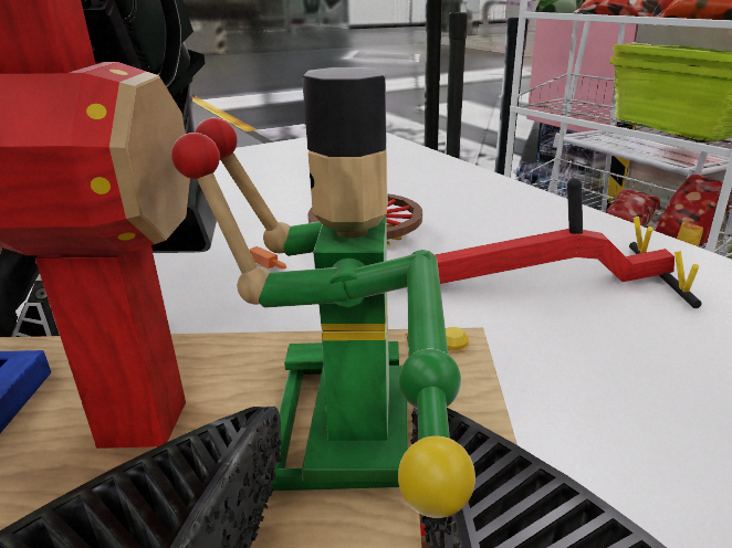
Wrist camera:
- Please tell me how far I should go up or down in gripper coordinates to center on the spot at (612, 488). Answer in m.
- 0.137 metres down
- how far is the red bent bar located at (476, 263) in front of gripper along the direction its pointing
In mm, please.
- 297 millimetres
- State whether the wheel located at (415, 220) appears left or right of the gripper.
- Right
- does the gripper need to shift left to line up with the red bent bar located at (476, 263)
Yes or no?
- No
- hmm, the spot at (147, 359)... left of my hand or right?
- Left
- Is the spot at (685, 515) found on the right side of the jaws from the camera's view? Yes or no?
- Yes
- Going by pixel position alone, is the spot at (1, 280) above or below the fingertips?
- Above
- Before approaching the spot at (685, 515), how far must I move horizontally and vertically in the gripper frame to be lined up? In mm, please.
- 130 millimetres to the right and 137 millimetres down
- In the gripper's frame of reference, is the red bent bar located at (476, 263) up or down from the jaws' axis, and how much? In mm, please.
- 114 millimetres down
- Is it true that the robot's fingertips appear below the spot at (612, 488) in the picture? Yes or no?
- No
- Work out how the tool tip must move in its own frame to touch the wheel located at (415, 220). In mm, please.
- 19 millimetres to the right, 110 millimetres down and 372 millimetres forward
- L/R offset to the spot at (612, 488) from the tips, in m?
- 0.104 metres to the right
